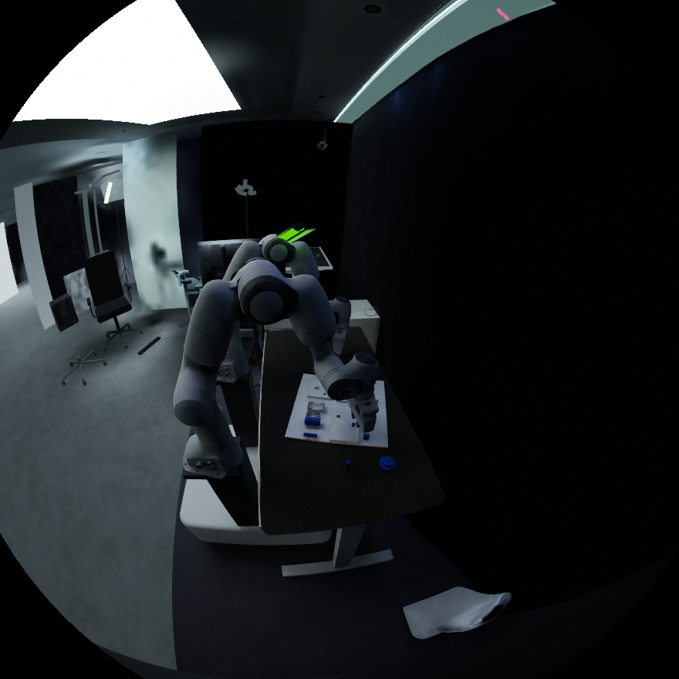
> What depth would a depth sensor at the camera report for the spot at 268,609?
87.7 centimeters
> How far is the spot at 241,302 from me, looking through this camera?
51.4 centimeters
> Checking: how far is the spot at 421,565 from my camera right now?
112.8 centimeters
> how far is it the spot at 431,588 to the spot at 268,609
88.0 centimeters
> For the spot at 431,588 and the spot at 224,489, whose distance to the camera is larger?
The spot at 431,588
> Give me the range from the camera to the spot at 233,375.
118.1 centimeters
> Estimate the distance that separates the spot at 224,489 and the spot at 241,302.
73.6 centimeters
